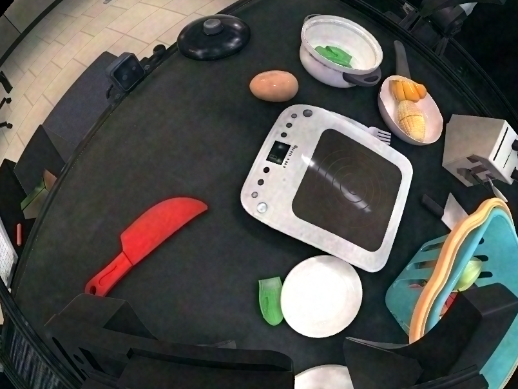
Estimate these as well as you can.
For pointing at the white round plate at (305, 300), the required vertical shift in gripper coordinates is down.
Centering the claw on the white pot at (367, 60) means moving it 0.125 m right and 0.259 m up.
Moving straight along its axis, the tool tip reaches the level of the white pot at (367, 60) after 0.253 m.
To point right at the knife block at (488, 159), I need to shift 0.257 m right and 0.131 m up.
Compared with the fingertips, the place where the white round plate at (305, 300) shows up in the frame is higher.
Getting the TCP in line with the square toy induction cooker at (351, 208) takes 0.069 m right and 0.055 m up.
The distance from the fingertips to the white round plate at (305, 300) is 0.122 m.
